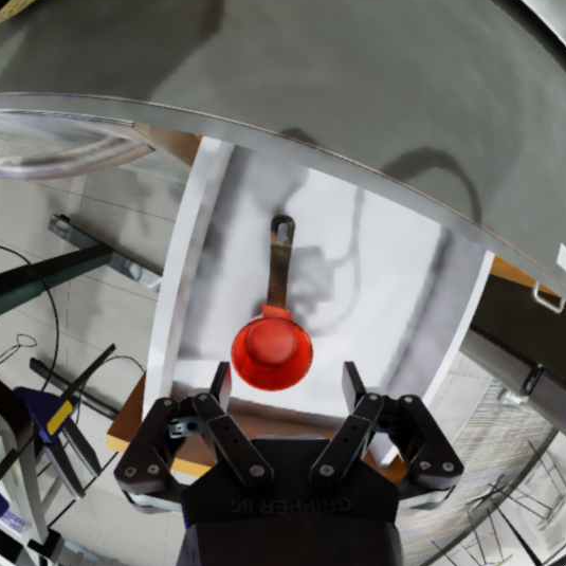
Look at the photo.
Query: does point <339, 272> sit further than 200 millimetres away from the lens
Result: yes
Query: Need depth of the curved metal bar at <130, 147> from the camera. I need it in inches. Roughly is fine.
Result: around 7 inches
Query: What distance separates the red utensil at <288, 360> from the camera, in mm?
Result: around 243 millimetres
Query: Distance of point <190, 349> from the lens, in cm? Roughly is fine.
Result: around 24 centimetres
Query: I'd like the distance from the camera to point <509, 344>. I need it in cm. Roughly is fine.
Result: around 43 centimetres
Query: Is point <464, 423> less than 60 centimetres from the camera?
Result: no
